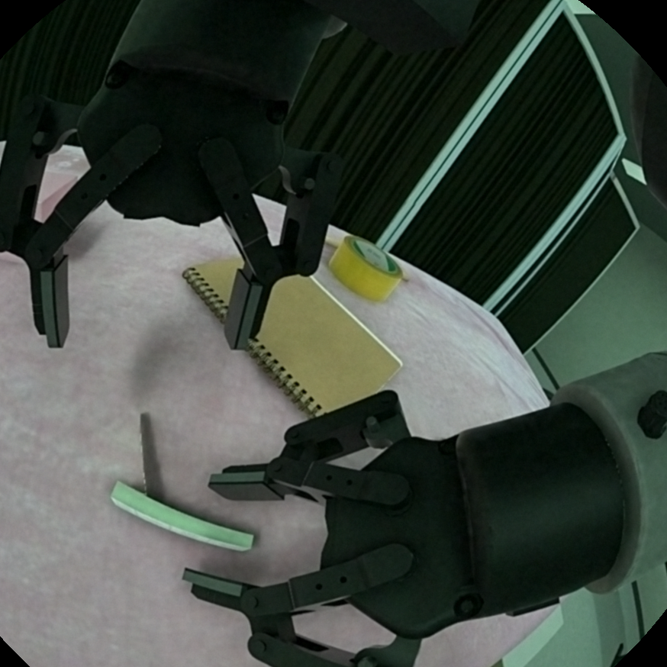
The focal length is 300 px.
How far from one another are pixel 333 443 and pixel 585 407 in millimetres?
120

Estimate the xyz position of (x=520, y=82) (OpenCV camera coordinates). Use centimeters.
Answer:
(51.7, -69.3, 49.3)

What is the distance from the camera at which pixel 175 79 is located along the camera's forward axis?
6.4cm

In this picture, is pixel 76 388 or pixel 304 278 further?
pixel 304 278

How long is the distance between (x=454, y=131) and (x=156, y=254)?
75.8 cm

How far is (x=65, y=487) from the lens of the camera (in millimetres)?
98

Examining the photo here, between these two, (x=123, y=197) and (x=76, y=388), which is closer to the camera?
(x=123, y=197)

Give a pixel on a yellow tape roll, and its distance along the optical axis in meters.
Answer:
[348,267], 0.406 meters

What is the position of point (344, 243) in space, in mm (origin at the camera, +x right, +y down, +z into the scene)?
(16, -129, 411)

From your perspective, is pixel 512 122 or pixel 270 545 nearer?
pixel 270 545

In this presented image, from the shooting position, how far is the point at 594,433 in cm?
6.2

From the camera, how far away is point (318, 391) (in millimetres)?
238

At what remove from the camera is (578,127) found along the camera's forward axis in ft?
1.99

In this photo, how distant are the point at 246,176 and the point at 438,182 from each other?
0.78m

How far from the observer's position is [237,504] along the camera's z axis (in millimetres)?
151

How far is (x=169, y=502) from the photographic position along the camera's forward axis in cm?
13.0

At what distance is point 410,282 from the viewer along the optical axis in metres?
0.58

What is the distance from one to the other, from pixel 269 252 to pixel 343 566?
125mm

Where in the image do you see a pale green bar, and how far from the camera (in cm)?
(154, 511), 10.8 cm
